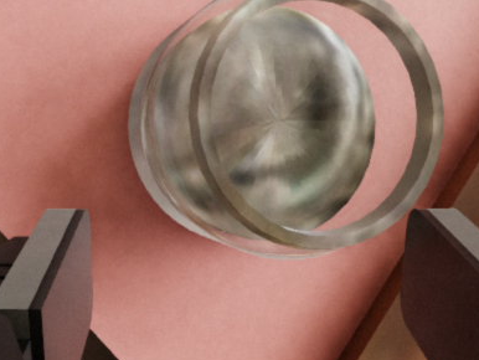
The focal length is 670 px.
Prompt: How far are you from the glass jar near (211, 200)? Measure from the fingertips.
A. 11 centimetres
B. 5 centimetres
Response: B. 5 centimetres

